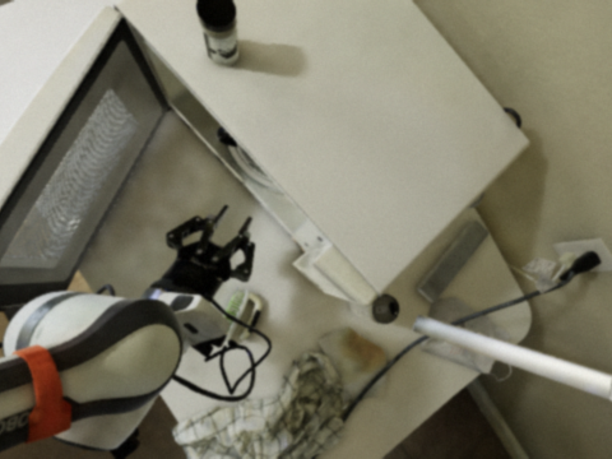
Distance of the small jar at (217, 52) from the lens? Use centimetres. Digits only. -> 48.5
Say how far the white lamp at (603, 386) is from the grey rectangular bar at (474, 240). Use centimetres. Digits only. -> 41.1
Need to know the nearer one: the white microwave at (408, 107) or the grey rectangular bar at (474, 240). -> white microwave
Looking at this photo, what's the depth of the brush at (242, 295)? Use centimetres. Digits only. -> 76.3
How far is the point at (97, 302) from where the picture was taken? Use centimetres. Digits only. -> 37.0
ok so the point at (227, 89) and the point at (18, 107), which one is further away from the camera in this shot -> point at (18, 107)
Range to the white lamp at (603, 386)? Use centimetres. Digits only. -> 48.5
